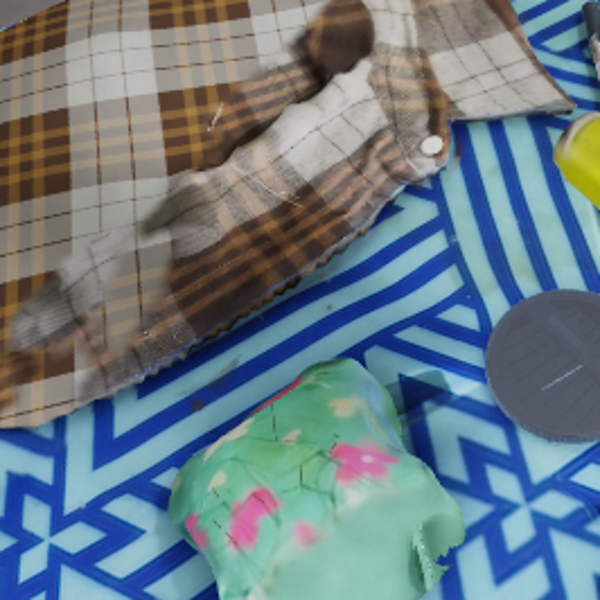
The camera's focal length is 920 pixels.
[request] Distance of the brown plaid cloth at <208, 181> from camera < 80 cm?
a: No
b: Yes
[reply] b: Yes
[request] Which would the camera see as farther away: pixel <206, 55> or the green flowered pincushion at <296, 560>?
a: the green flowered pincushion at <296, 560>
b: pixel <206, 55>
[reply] b: pixel <206, 55>
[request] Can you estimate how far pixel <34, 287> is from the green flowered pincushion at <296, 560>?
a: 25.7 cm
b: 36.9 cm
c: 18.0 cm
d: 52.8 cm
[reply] c: 18.0 cm
